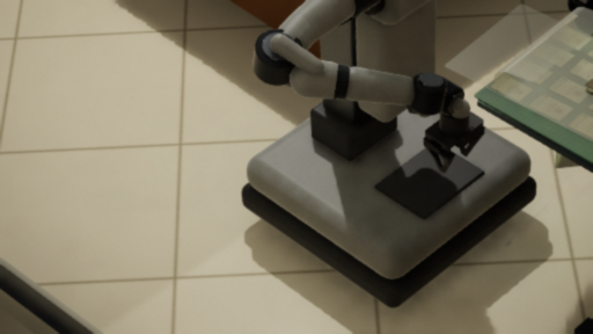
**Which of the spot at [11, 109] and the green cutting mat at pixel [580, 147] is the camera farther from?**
spot at [11, 109]

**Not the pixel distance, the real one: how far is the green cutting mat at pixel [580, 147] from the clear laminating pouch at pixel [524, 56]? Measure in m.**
0.19

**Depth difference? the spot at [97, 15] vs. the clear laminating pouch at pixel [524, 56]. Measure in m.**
1.78

